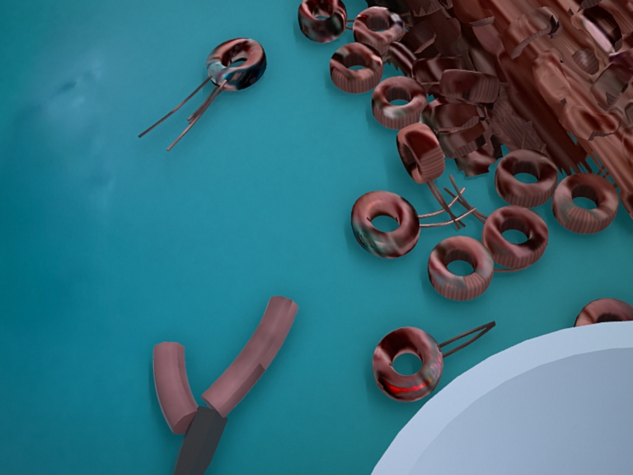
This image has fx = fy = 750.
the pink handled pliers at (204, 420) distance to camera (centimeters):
28.2
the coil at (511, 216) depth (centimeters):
31.9
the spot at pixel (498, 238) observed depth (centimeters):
31.3
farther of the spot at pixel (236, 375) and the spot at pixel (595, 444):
spot at pixel (236, 375)
